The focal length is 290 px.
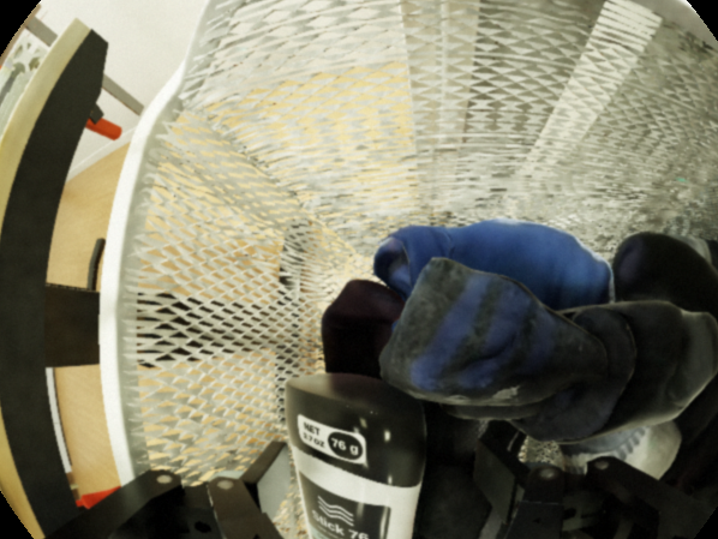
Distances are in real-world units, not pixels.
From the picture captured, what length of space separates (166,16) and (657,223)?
1368mm

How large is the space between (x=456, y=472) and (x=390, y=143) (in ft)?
0.476

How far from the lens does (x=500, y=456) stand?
3.16 inches

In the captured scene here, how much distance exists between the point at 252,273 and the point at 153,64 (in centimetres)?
143.4

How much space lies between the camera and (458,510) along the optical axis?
9.3 centimetres

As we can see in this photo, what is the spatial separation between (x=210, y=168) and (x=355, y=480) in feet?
0.419

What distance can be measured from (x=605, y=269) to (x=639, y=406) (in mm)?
83

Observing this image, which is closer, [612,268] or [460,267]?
[460,267]

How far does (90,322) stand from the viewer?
0.713ft

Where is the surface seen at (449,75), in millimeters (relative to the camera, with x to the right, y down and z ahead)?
(26, -56, 68)

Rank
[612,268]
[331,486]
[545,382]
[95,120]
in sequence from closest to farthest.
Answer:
1. [545,382]
2. [331,486]
3. [612,268]
4. [95,120]

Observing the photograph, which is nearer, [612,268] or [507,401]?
[507,401]

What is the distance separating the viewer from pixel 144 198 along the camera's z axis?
7.2 cm

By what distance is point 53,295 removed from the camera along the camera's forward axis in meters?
0.172

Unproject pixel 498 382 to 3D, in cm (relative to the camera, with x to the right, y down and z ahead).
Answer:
(4.1, 3.3, 7.4)

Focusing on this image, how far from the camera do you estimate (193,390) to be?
0.084m

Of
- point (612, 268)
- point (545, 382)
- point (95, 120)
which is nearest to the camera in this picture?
point (545, 382)

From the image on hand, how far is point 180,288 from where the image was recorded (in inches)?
40.45

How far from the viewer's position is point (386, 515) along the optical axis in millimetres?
84

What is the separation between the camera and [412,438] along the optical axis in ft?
0.279

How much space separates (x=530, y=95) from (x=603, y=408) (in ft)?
1.646

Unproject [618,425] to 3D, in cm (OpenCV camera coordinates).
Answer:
(8.8, 5.2, 6.0)

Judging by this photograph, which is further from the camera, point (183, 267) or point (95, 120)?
point (95, 120)
